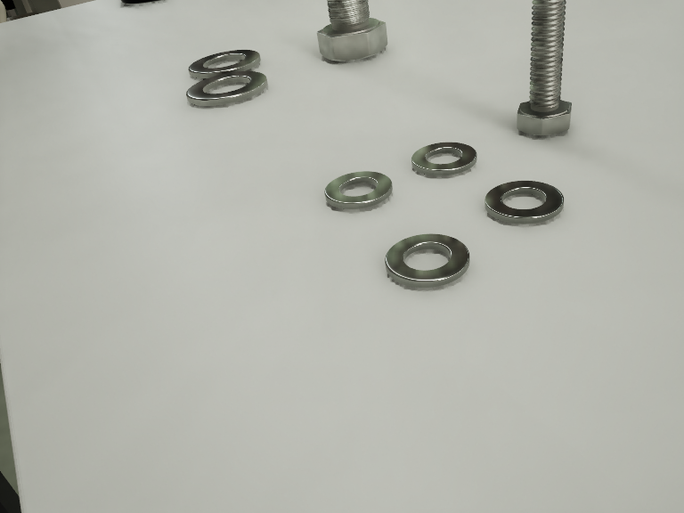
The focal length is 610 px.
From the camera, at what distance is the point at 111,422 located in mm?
117

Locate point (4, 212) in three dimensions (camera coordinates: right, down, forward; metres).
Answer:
(-0.114, -0.015, 0.204)

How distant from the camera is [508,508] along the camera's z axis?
9.0 centimetres

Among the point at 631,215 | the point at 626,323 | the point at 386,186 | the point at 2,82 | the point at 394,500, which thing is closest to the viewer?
the point at 394,500

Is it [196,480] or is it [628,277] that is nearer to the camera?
[196,480]

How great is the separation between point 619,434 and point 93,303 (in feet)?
0.396

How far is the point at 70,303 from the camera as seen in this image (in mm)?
153

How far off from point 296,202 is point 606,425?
0.107 m

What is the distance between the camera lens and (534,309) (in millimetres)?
126

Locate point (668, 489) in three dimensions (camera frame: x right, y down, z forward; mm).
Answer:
(48, 34, 89)

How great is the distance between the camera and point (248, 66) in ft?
0.976

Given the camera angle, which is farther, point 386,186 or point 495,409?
point 386,186

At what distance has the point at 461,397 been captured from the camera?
0.109m

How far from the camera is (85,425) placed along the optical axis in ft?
0.384

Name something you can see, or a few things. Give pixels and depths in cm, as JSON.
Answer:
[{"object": "metal washer", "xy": [466, 160], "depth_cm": 18.0}, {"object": "thin steel bolt", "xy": [543, 62], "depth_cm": 18.1}, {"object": "large silver washer", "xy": [202, 72], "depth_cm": 29.6}]

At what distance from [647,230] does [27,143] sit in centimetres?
24.0

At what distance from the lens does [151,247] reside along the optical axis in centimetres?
17.0

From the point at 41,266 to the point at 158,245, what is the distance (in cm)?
3.3
